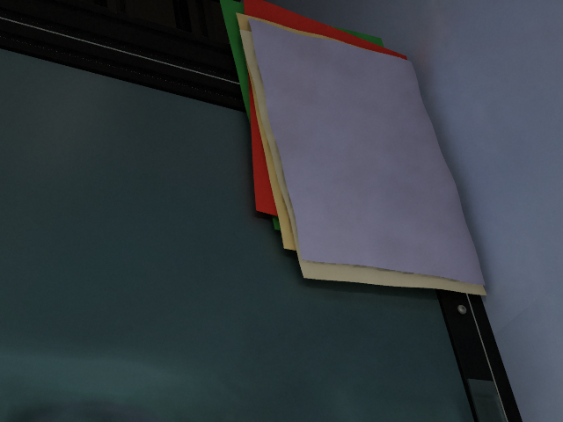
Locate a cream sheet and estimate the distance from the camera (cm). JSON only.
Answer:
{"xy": [338, 271], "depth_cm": 91.0}

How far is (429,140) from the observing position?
1.092 metres

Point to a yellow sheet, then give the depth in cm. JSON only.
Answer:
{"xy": [280, 198], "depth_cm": 93.3}

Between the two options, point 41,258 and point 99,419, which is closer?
point 99,419

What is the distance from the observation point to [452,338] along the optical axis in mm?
951

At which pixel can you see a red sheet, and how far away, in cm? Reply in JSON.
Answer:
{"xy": [265, 11], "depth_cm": 109.5}

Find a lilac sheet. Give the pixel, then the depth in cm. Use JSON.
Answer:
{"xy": [344, 135], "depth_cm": 102.4}

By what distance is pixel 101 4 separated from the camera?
3.358 ft

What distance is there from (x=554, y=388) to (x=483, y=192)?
221 mm

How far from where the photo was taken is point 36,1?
94.4 cm

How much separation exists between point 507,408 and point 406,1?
51.7 centimetres

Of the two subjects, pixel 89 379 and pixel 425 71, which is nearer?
pixel 89 379

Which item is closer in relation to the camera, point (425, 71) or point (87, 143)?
point (87, 143)

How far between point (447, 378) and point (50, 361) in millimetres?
369

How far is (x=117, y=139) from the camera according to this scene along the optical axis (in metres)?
0.895

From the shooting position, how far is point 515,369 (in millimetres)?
947

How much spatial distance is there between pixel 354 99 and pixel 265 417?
0.400 meters

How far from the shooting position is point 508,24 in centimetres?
104.5

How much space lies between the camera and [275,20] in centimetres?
109.6

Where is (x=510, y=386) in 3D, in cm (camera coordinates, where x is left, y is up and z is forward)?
(-21.2, -16.2, 94.9)

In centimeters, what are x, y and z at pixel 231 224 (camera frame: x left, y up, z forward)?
(4.4, -1.2, 90.1)
